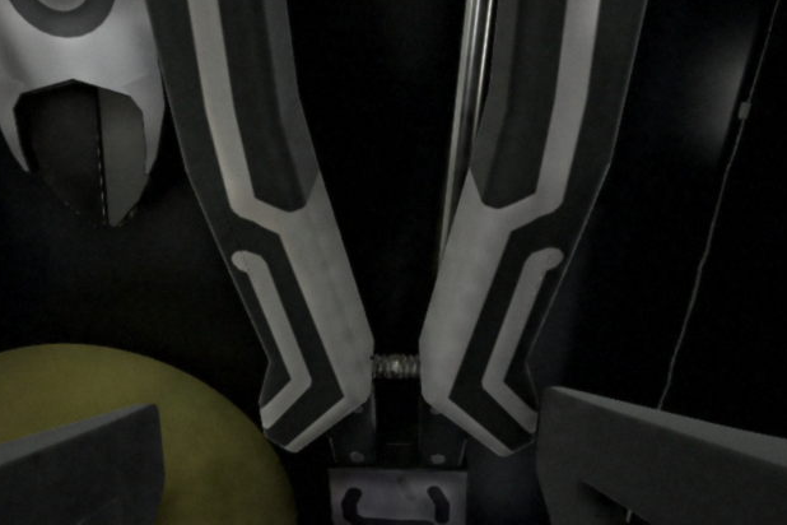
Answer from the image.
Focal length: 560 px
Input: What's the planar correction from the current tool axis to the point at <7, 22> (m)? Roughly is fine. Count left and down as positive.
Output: (0.05, -0.06)
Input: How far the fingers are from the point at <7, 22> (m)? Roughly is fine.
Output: 0.08
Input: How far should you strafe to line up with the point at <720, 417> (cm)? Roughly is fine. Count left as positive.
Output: -7
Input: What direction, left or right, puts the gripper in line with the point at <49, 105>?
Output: left
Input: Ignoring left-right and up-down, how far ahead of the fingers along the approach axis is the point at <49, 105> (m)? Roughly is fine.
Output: 0.02
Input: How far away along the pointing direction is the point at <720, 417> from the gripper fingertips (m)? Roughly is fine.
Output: 0.02
